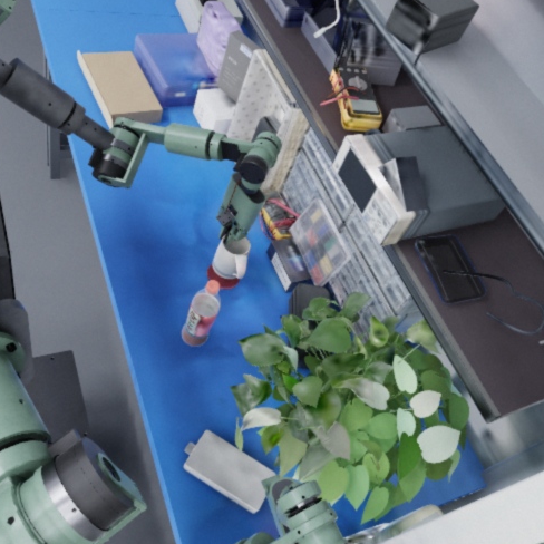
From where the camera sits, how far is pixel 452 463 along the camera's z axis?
1186 mm

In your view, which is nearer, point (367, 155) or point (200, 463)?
point (367, 155)

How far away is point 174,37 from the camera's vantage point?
189.6cm

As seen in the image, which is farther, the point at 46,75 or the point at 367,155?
the point at 46,75

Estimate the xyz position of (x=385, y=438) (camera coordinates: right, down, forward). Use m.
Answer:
(0.221, 0.325, 1.112)

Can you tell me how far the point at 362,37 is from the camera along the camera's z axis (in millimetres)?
1282

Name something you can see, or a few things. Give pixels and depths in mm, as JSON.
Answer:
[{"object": "green potted plant", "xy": [338, 435], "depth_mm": 1091}, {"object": "white mug", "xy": [236, 261], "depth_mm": 1379}, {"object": "clear compartment box", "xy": [322, 241], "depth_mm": 1483}, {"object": "clear plastic bottle", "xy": [205, 302], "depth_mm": 1222}, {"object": "brown cardboard box", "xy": [104, 79], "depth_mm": 1734}]

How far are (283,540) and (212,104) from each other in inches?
54.03

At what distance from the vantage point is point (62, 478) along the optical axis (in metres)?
0.52

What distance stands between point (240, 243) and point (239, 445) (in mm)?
531

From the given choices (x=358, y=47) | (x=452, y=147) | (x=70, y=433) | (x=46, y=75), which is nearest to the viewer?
(x=70, y=433)

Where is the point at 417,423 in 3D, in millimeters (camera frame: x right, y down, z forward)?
(307, 319, 1203)

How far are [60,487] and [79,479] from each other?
0.057 ft

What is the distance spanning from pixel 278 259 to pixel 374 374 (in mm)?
498

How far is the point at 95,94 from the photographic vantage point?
173.3 cm

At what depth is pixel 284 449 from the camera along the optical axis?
1088mm

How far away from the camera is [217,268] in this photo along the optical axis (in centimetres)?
144.9

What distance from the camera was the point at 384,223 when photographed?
3.416 ft
